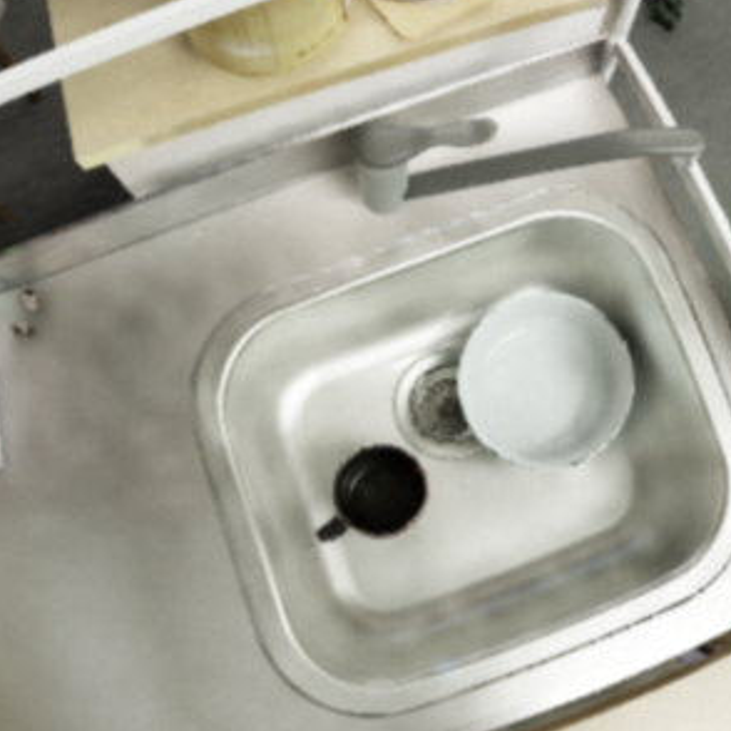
the pale blue bowl at pixel (558, 411) depth value - 81 cm.
the small cutting board at pixel (406, 13) depth estimate - 74 cm.
depth at the spot at (317, 481) - 82 cm.
